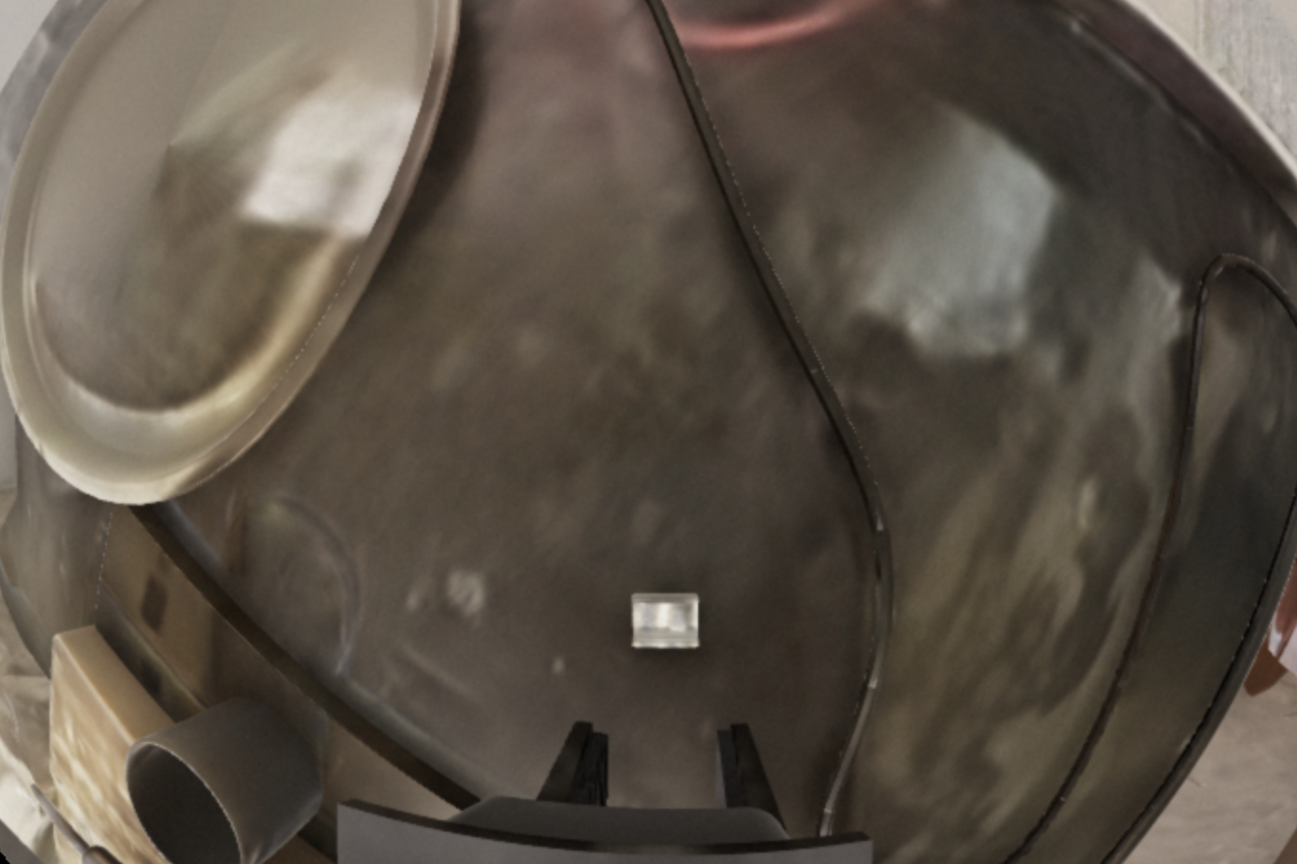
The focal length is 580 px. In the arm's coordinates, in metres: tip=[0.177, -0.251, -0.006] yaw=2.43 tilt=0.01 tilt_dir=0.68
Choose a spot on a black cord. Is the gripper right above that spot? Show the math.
Black cord: at (840, 424)
Going straight down, the gripper lands at: (664, 713)
Gap right in the image ≈ 0.043 m
Gap up in the image ≈ 0.076 m
Image right, in the arm's axes = (cos(yaw), sin(yaw)) = (cos(2.43), sin(2.43)) = (-0.757, 0.653)
Image up, in the arm's axes = (-sin(yaw), cos(yaw)) = (-0.653, -0.757)
Move = gap right × image right + gap up × image up = 0.043 × (-0.757, 0.653) + 0.076 × (-0.653, -0.757) = (-0.082, -0.029) m
Goal = tip + move = (0.177, -0.251) + (-0.082, -0.029) = (0.095, -0.280) m
Length of the move = √((-0.082)² + (-0.029)²) = 0.087 m
Lined up (within 0.02 m)? 0.087 ≥ 0.02, so no
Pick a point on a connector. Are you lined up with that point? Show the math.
Connector: at (651, 622)
Going straight down, the gripper lands at: (664, 713)
Gap right in the image ≈ -0.003 m
Gap up in the image ≈ 0.028 m
Image right, in the arm's axes = (cos(yaw), sin(yaw)) = (cos(2.43), sin(2.43)) = (-0.757, 0.653)
Image up, in the arm's axes = (-sin(yaw), cos(yaw)) = (-0.653, -0.757)
Move = gap right × image right + gap up × image up = -0.003 × (-0.757, 0.653) + 0.028 × (-0.653, -0.757) = (-0.016, -0.023) m
Goal = tip + move = (0.177, -0.251) + (-0.016, -0.023) = (0.161, -0.274) m
Length of the move = √((-0.016)² + (-0.023)²) = 0.028 m
Lined up (within 0.02 m)? 0.028 ≥ 0.02, so no
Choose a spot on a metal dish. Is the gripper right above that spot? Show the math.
Metal dish: at (220, 229)
Going straight down, the gripper lands at: (664, 713)
Gap right in the image ≈ -0.143 m
Gap up in the image ≈ 0.134 m
Image right, in the arm's axes = (cos(yaw), sin(yaw)) = (cos(2.43), sin(2.43)) = (-0.757, 0.653)
Image up, in the arm's axes = (-sin(yaw), cos(yaw)) = (-0.653, -0.757)
Move = gap right × image right + gap up × image up = -0.143 × (-0.757, 0.653) + 0.134 × (-0.653, -0.757) = (0.021, -0.195) m
Goal = tip + move = (0.177, -0.251) + (0.021, -0.195) = (0.198, -0.446) m
Length of the move = √(0.021² + (-0.195)²) = 0.196 m
Lined up (within 0.02 m)? 0.196 ≥ 0.02, so no
